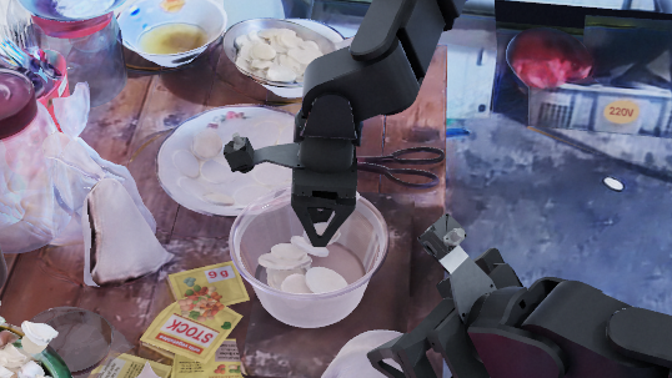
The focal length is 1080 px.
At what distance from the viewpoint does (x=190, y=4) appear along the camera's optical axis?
1655mm

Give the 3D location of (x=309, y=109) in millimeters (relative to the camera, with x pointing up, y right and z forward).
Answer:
(79, -27, 1071)

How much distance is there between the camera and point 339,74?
3.459ft

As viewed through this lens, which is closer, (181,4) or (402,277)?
(402,277)

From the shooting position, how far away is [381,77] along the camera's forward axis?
3.448 feet

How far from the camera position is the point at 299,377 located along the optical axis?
3.869 ft

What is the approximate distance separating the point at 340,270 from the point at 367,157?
0.757ft

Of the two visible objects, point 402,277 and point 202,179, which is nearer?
point 402,277

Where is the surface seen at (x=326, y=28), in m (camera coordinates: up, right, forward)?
(0.238, -0.014, 1.590)

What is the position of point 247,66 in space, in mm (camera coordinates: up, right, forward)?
(171, -123, 1506)

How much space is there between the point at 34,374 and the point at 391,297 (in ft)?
1.356

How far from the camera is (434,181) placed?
1.417m

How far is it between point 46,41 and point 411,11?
594 mm

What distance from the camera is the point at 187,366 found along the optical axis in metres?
1.201

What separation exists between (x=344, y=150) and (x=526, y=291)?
319mm

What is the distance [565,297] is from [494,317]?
58 millimetres

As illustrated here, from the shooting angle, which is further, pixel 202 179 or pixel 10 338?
pixel 202 179

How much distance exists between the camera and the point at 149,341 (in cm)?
122.8

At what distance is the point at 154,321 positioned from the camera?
49.10 inches

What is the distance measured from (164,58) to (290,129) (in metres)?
0.237

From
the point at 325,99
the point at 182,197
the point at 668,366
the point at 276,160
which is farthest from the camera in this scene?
the point at 182,197

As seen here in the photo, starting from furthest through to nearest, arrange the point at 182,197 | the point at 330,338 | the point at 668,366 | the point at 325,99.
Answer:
the point at 182,197, the point at 330,338, the point at 325,99, the point at 668,366

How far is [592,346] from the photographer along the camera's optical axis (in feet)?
2.542
